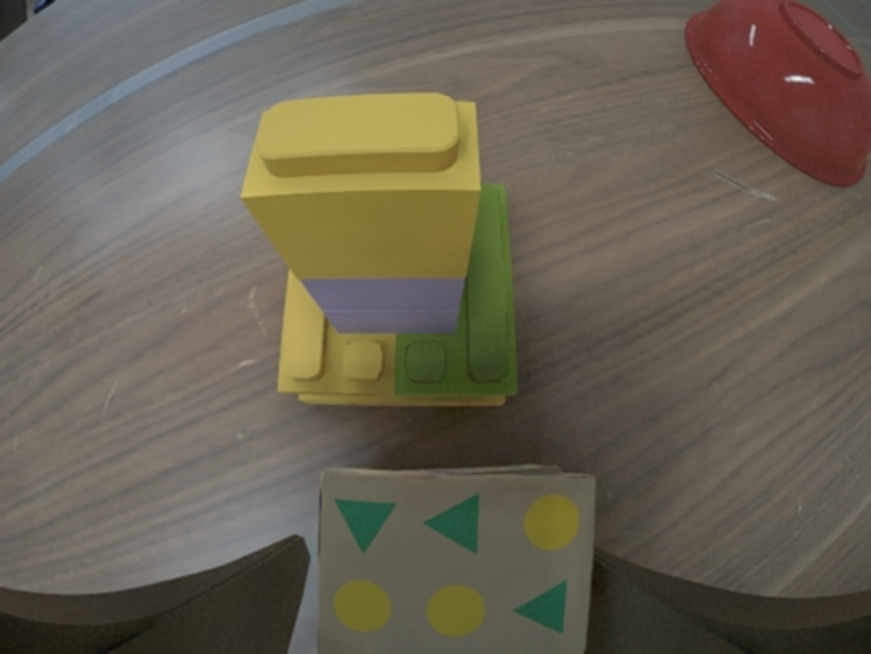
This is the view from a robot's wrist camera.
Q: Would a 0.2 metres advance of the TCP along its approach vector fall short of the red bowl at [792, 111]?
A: no
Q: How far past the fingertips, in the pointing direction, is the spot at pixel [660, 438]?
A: 3.6 centimetres
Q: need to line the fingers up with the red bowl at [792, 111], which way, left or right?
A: right
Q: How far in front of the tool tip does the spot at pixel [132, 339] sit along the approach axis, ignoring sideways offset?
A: 6.1 centimetres
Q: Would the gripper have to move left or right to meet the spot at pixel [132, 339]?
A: left
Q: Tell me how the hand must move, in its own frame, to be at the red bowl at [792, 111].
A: right: 18.7 centimetres, up: 12.8 centimetres, forward: 12.7 centimetres
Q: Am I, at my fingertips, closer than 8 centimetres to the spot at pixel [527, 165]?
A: no
